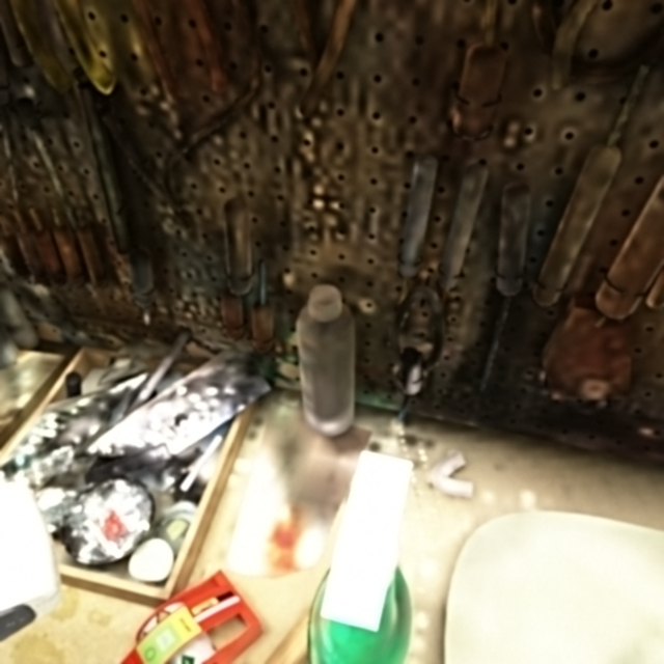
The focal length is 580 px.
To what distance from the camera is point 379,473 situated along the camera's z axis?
10.86 inches

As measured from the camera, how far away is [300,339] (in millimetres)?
511

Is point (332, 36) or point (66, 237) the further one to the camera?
point (66, 237)

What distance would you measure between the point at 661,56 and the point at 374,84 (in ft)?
0.553

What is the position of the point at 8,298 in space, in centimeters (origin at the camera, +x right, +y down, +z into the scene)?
(-35.8, -3.7, 63.9)

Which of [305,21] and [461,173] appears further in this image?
[461,173]

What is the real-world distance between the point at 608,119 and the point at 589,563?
0.310 meters

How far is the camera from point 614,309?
412 millimetres

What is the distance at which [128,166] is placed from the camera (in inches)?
19.07

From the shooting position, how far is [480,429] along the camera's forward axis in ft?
1.977

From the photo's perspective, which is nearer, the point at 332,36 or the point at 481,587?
the point at 332,36

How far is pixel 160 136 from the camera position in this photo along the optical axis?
1.492ft

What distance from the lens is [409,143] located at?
1.326ft

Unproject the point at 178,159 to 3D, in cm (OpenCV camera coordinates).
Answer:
(-12.4, -14.0, 46.5)

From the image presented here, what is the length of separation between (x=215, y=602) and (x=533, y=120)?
1.361 ft

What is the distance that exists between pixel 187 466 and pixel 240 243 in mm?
241

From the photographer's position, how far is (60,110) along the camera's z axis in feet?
1.517
